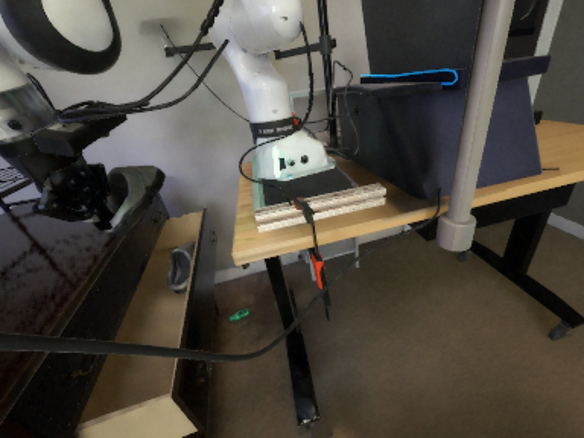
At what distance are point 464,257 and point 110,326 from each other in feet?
5.358

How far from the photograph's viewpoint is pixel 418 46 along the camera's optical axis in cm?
53.6

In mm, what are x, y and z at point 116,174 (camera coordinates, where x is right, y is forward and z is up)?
(-362, 585, 97)

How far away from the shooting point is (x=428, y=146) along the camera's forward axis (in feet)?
1.631

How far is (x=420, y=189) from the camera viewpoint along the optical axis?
505mm

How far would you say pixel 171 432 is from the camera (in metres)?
0.515

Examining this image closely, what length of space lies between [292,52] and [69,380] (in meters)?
1.096

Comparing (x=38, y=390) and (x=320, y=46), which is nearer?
(x=38, y=390)

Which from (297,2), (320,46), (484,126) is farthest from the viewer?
(320,46)

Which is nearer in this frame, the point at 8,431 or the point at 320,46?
the point at 8,431

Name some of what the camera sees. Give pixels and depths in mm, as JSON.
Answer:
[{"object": "dark dresser", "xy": [123, 271], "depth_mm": 699}, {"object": "grey slipper", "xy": [128, 212], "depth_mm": 502}]

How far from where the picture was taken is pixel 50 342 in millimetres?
91

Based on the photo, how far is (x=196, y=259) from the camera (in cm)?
80.6

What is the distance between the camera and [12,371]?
0.386 meters

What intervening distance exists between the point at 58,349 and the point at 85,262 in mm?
629

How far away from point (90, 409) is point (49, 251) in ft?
1.232

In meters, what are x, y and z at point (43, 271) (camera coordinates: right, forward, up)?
(-0.514, 0.603, -0.110)

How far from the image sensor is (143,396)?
61.5cm
